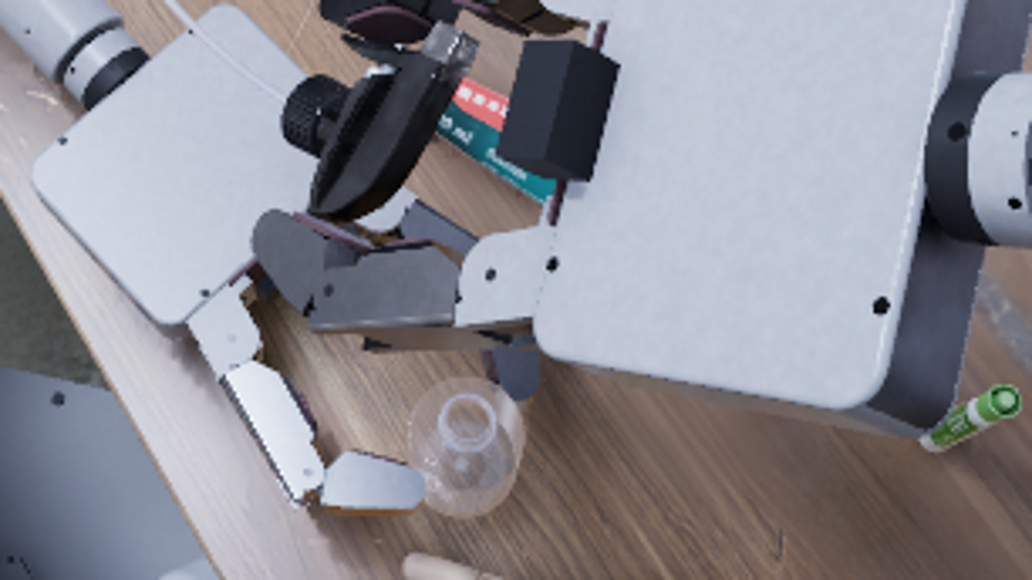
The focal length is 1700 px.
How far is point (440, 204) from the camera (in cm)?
104.9
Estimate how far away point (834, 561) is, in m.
0.969
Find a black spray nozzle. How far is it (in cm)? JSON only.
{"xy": [349, 177], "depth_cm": 66.2}
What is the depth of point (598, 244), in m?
0.531
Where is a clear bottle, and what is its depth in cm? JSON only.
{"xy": [467, 423], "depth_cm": 97.0}
